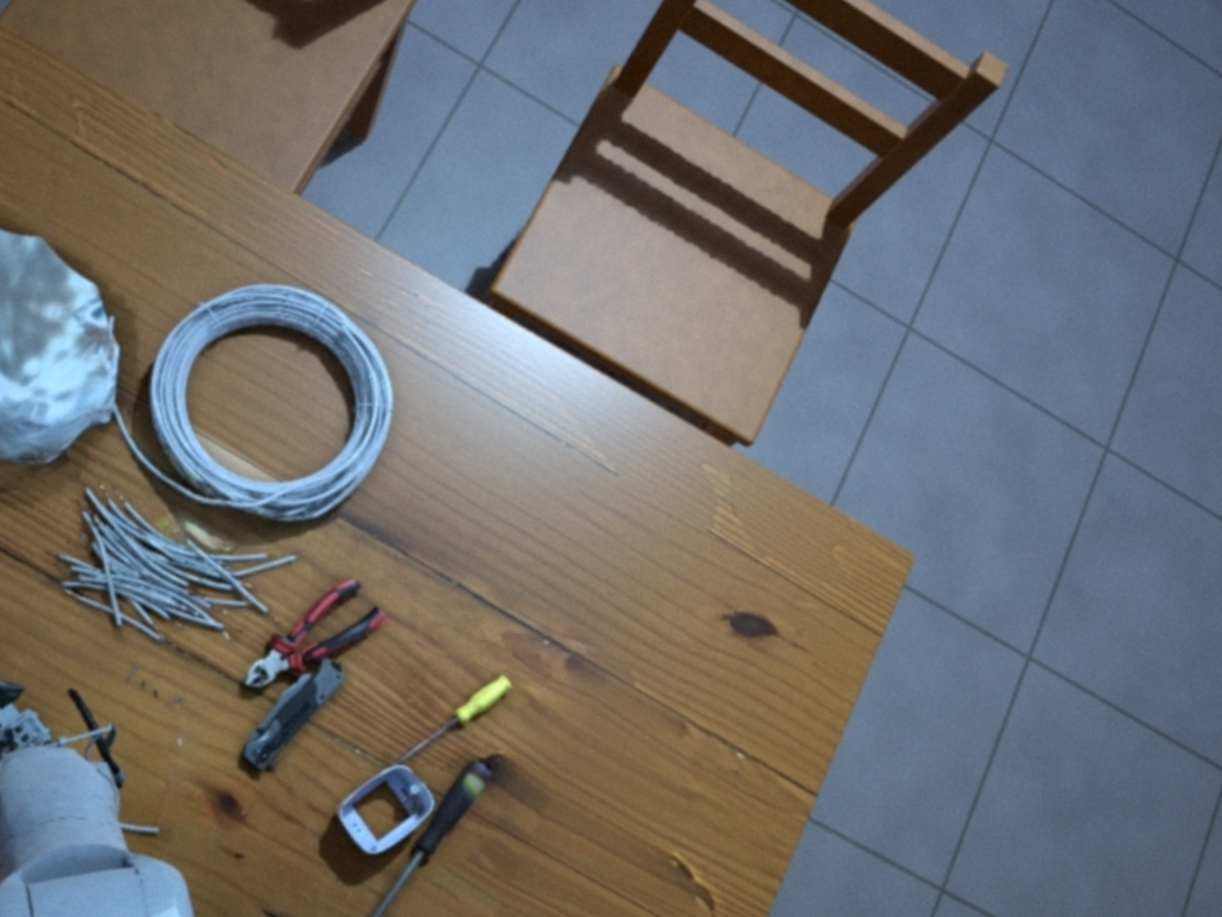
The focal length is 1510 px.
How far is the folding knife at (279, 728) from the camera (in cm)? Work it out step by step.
True span ≈ 13.1 cm
Opposite edges: (252, 765), (331, 661)
Apparent span = sqrt((331 - 252)^2 + (765 - 661)^2) = 131 px
Depth = focal length * true span / apparent span = 1510 * 13.1 / 131 = 151.0 cm
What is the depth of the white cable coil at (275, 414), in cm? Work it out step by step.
True span ≈ 24.7 cm
Opposite edges: (171, 332), (361, 481)
Apparent span = sqrt((361 - 171)^2 + (481 - 332)^2) = 241 px
Depth = focal length * true span / apparent span = 1510 * 24.7 / 241 = 154.8 cm
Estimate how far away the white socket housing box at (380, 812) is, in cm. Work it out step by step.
True span ≈ 8.8 cm
Opposite edges: (350, 835), (421, 782)
Apparent span = sqrt((421 - 350)^2 + (835 - 782)^2) = 89 px
Depth = focal length * true span / apparent span = 1510 * 8.8 / 89 = 149.3 cm
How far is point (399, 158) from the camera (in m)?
2.537
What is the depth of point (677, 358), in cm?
208.4
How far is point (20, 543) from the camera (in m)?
1.504
